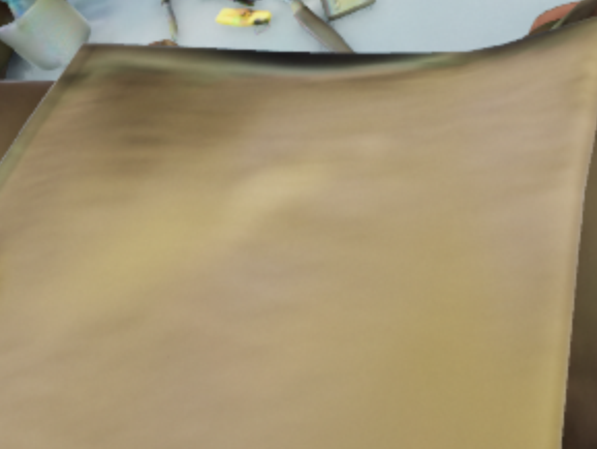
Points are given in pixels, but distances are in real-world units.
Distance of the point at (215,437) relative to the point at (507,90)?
The distance is about 15.6 centimetres.
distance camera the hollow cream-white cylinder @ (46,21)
Roughly 76.3 centimetres from the viewpoint.
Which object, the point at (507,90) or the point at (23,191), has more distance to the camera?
The point at (23,191).
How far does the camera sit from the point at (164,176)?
Close to 24.9 centimetres.
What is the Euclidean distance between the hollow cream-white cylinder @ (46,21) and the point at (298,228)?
roughly 68.3 centimetres
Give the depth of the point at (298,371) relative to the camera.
Its depth is about 19.0 centimetres.
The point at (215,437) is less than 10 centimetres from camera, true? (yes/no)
No
